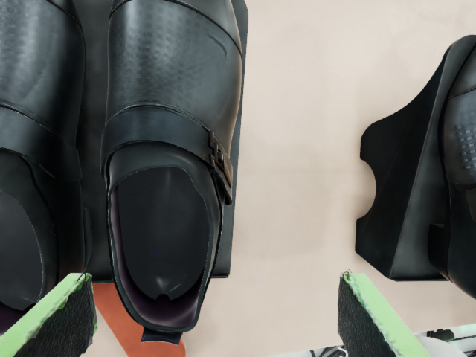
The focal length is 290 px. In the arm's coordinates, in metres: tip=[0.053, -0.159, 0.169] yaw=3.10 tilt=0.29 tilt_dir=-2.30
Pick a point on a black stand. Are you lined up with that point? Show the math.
Black stand: at (411, 172)
Where the gripper would land: (201, 230)
Error right in the picture ≈ 0.214 m
Error up in the picture ≈ 0.046 m
Picture right, in the arm's axes = (cos(yaw), sin(yaw)) = (cos(3.10), sin(3.10)) = (-0.999, 0.042)
Picture up, in the arm's axes = (-sin(yaw), cos(yaw)) = (-0.042, -0.999)
Move = error right × picture right + error up × picture up = 0.214 × (-0.999, 0.042) + 0.046 × (-0.042, -0.999) = (-0.216, -0.037) m
New position = tip + move = (0.053, -0.159) + (-0.216, -0.037) = (-0.163, -0.196) m
Distance to move = √((-0.216)² + (-0.037)²) = 0.219 m
Lined up (within 0.02 m)? 0.219 ≥ 0.02, so no
